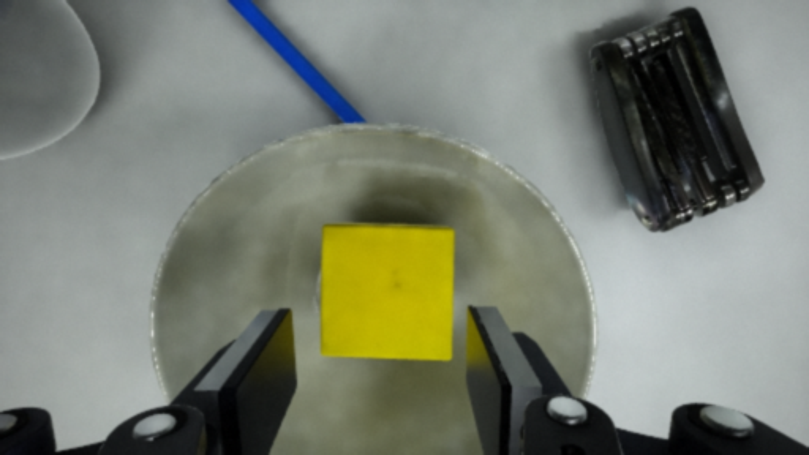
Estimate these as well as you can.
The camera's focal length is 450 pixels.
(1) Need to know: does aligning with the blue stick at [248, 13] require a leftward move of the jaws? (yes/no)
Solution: yes
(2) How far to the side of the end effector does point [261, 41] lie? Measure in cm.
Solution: left: 6 cm
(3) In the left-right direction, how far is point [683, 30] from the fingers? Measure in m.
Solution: right: 0.12 m
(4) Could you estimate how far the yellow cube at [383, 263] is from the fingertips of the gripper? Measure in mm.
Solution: about 56 mm
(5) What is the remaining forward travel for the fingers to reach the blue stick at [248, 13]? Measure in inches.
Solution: about 4 in
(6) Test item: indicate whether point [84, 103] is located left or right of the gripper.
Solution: left
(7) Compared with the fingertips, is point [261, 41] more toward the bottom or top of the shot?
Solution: top
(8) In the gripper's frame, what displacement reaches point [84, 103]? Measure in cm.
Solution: left: 14 cm, up: 7 cm, forward: 10 cm
